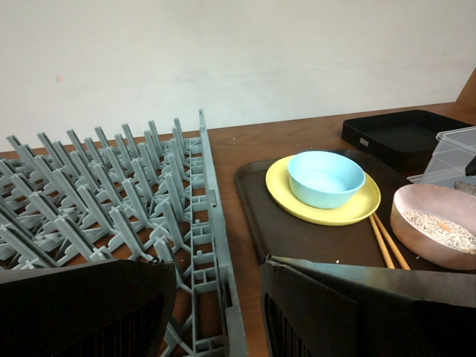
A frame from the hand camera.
How far past the fingertips, in the pointing direction, is the wooden chopstick at pixel (x=383, y=250), in mm? Digits only.
=> 185
Is the gripper to the left of the wooden chopstick at pixel (x=383, y=250) in the image? Yes or no?
=> Yes
What's the move from fingertips to the pale pink bowl at pixel (x=409, y=196), per gripper axis, in mm? Digits only. Positive means right and up and forward.
=> [264, 4, 229]
left shift needed to align gripper with the light blue bowl at pixel (x=332, y=181)? Yes or no?
=> No
